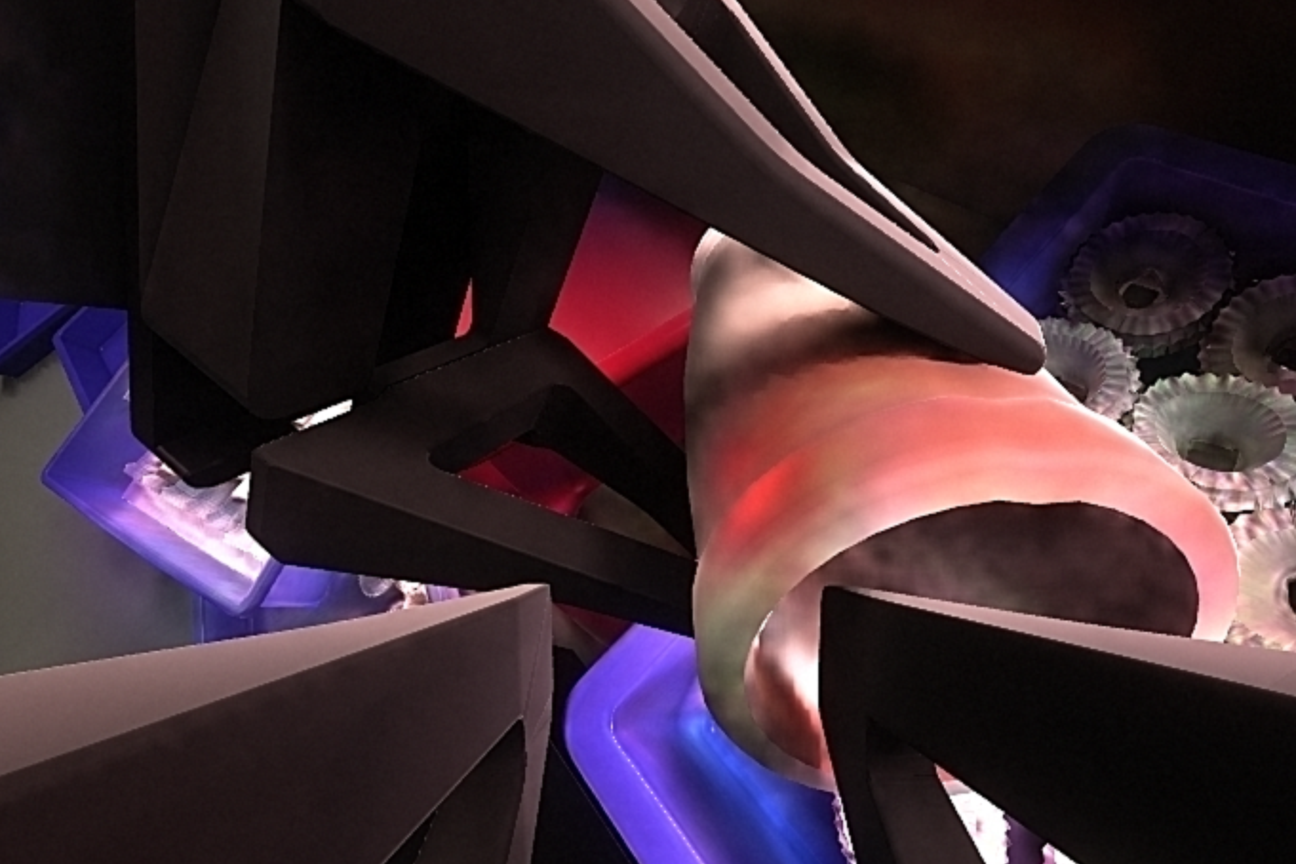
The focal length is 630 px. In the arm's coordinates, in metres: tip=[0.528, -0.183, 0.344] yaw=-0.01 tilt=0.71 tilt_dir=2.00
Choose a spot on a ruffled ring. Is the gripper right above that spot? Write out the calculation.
Ruffled ring: at (1152, 248)
Spot straight below the gripper: (857, 709)
Gap right in the image ≈ 0.170 m
Gap up in the image ≈ 0.200 m
Image right, in the arm's axes = (cos(yaw), sin(yaw)) = (cos(-0.01), sin(-0.01)) = (1.000, -0.010)
Image up, in the arm's axes = (-sin(yaw), cos(yaw)) = (0.010, 1.000)
Move = gap right * image right + gap up * image up = 0.170 * (1.000, -0.010) + 0.200 * (0.010, 1.000) = (0.172, 0.198) m
Target = tip + move = (0.528, -0.183) + (0.172, 0.198) = (0.700, 0.015) m
Distance to move = sqrt(0.172^2 + 0.198^2) = 0.262 m
Lined up (within 0.02 m)? 0.262 >= 0.02, so no
